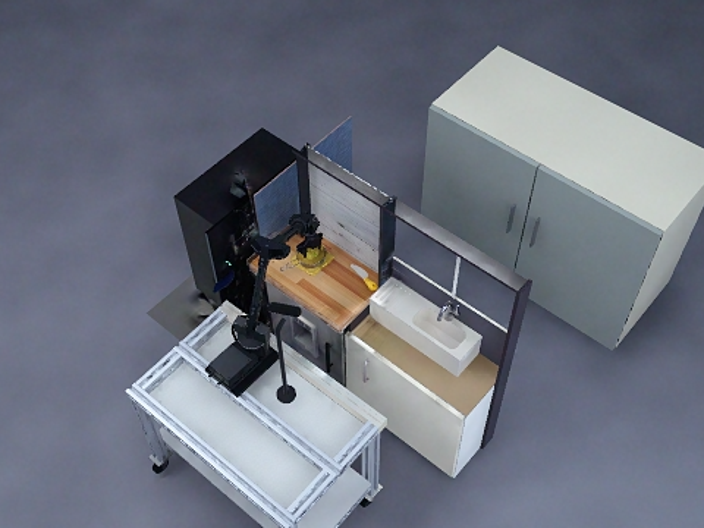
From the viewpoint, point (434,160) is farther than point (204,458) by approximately 0.76 m.
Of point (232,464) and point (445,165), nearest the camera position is point (232,464).
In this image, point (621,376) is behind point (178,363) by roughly 0.53 m.
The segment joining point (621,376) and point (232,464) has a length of 1.52 m.
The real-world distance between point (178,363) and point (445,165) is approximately 1.22 m.
